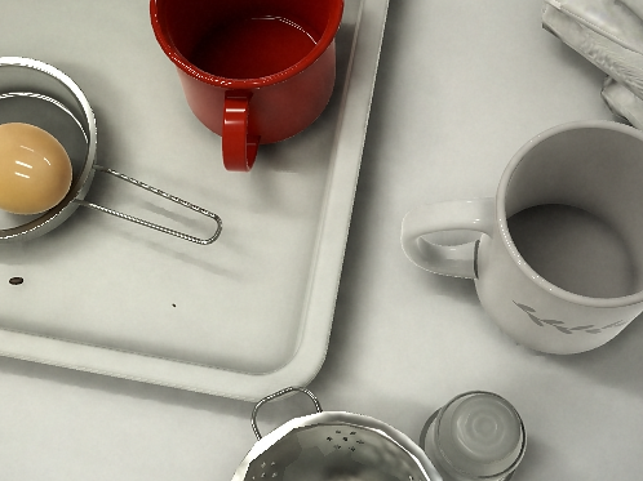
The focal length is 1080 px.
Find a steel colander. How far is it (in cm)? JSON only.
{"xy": [367, 467], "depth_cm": 49.7}
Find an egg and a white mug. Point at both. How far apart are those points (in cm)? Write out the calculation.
Egg: pixel (16, 151), depth ≈ 51.9 cm
White mug: pixel (595, 237), depth ≈ 53.1 cm
Gap across the image ≈ 28.6 cm
Depth gap = 53.1 - 51.9 = 1.2 cm
Distance = √(gap across the image² + depth gap²) = √(28.6² + 1.2²) = 28.6 cm
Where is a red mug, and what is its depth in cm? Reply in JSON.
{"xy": [270, 39], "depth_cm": 58.1}
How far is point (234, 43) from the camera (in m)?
0.582
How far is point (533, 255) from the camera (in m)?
0.531
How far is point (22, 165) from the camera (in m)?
0.516
